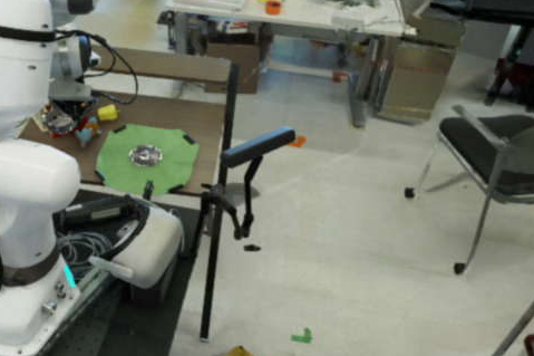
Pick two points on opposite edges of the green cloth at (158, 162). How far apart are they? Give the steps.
Actual size ~ 29.0 cm
Edges: (99, 155), (192, 166)
Apparent size = sqrt((192 - 99)**2 + (166 - 155)**2) = 94 px
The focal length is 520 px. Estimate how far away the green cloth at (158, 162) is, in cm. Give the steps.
Depth = focal length * actual size / apparent size = 520 * 29.0 / 94 = 160.4 cm
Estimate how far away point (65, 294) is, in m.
1.024
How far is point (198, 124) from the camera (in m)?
1.739
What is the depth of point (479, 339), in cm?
197.5
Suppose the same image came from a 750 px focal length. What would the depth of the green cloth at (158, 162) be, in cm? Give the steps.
Depth = focal length * actual size / apparent size = 750 * 29.0 / 94 = 231.4 cm
